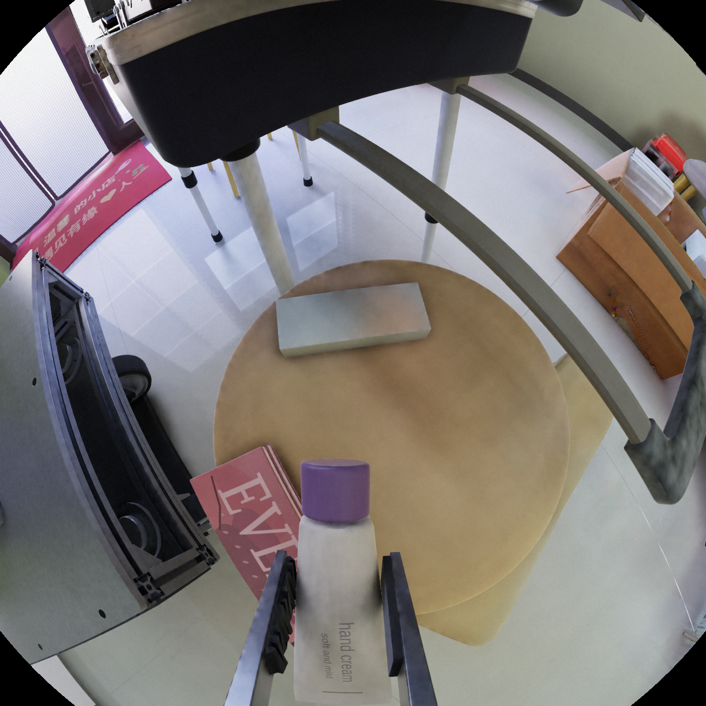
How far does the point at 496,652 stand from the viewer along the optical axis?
425 mm

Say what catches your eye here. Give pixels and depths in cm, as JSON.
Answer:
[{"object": "rectangular box", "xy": [333, 329], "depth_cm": 22.8}, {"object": "white tube", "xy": [353, 641], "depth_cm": 8.6}]

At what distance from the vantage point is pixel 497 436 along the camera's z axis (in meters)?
0.220

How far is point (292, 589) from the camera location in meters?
0.094

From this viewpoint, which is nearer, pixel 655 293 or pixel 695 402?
pixel 695 402

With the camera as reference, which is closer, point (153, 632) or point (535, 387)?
point (535, 387)

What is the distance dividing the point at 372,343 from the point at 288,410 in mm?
82

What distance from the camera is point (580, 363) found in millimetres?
131

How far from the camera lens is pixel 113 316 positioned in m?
0.698

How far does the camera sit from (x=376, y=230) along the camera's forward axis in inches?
30.42

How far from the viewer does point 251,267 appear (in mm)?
737

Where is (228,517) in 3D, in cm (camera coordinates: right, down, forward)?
(-8.7, 11.4, 18.2)

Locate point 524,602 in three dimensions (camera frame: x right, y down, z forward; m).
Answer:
(0.394, 0.573, 0.470)

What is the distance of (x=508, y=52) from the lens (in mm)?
183

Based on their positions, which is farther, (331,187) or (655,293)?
(331,187)

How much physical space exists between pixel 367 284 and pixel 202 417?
53.2 centimetres

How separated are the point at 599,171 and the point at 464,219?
3.125 feet

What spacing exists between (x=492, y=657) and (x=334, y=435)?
0.771 metres
